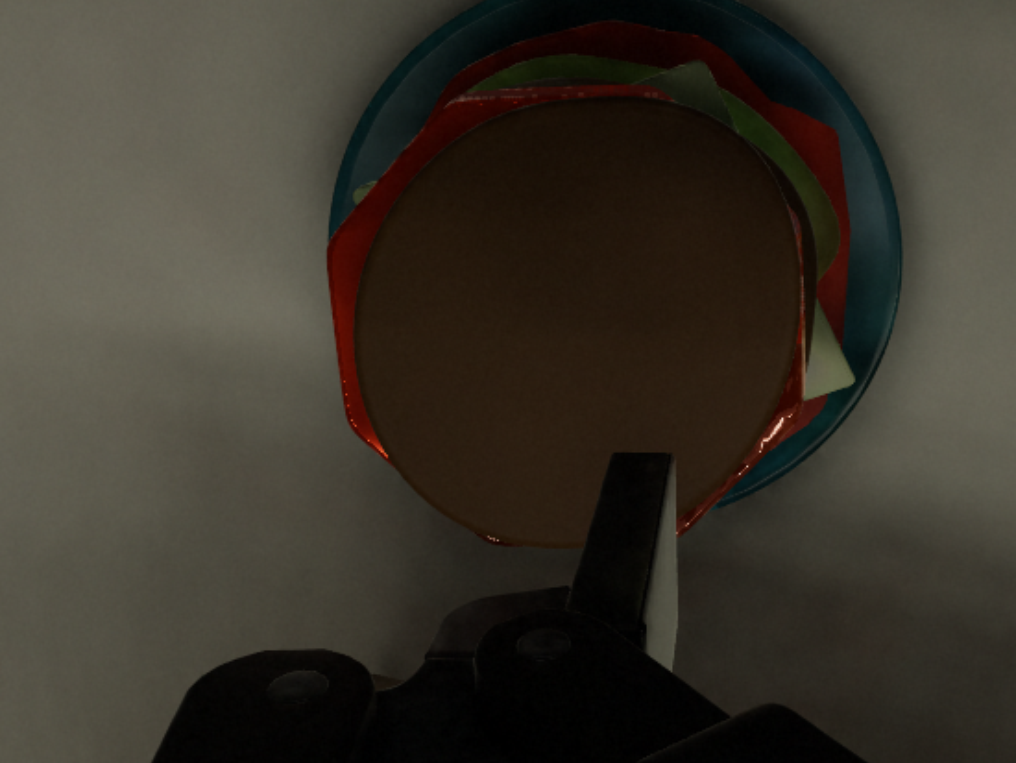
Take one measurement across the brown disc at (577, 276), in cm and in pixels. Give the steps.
Real size: about 6.4 cm
Opposite edges: (577, 98), (577, 548)
Apparent size = 548 - 98 = 450 px
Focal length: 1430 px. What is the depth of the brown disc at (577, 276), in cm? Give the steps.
Distance from the camera = focal length * real size / apparent size = 1430 * 6.4 / 450 = 20.3 cm
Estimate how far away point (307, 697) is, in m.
0.105
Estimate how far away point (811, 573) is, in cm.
27.4
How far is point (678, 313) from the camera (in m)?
0.193
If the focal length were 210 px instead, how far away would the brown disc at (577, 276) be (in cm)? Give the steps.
Distance from the camera = focal length * real size / apparent size = 210 * 6.4 / 450 = 3.0 cm
